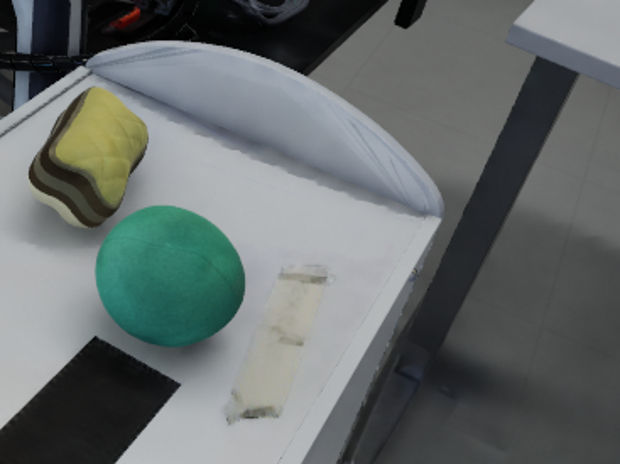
Prompt: will need to grip the green plush toy located at (169, 299), how wide is it
Answer in centimetres. Use a full sentence.
Response: Side to side, the width of the green plush toy located at (169, 299) is about 6.9 cm.

Prompt: Out of the green plush toy located at (169, 299) and the yellow striped plush toy located at (88, 134), which is closer in? Use a full sentence.
Response: The nearer to the camera, of the green plush toy located at (169, 299) and the yellow striped plush toy located at (88, 134), is the green plush toy.

Prompt: Quick one: is the yellow striped plush toy located at (88, 134) under 3.7 cm wide? Yes or no?
Response: no

Prompt: Measure the yellow striped plush toy located at (88, 134) to the green plush toy located at (169, 299), straight line. Answer in centimetres. Use a full sentence.
Response: The vector from the yellow striped plush toy located at (88, 134) to the green plush toy located at (169, 299) has a length of 11.9 cm.

